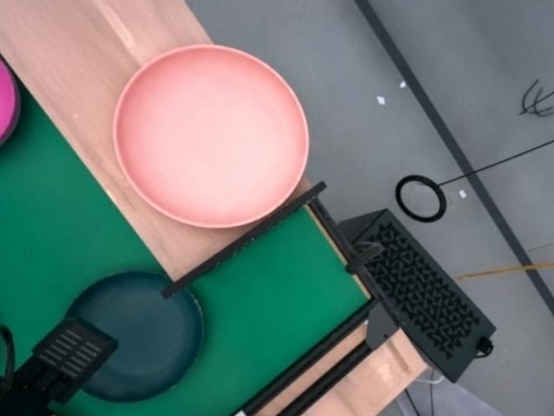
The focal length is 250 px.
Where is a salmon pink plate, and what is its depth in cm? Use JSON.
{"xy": [219, 168], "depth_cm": 28.7}
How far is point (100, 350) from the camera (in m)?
0.26
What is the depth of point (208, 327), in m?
0.42
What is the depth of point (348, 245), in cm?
45.5
